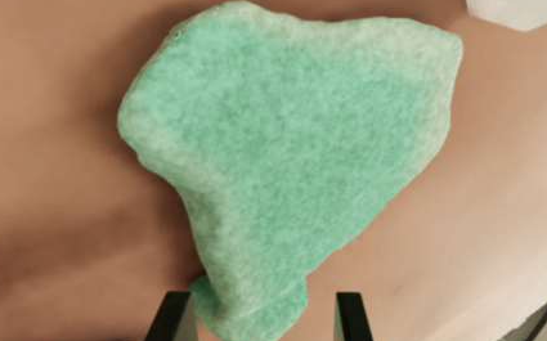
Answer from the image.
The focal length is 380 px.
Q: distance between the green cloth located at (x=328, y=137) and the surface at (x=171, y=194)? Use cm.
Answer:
Approx. 6.9 cm.
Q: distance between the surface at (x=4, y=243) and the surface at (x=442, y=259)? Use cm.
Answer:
Approx. 33.6 cm.
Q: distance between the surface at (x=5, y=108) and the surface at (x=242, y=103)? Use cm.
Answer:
Approx. 6.9 cm.
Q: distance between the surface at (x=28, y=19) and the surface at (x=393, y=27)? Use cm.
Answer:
Approx. 11.6 cm.
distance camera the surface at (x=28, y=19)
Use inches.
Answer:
Approx. 4.1 in.
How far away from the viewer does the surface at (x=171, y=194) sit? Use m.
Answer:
Approx. 0.159 m.
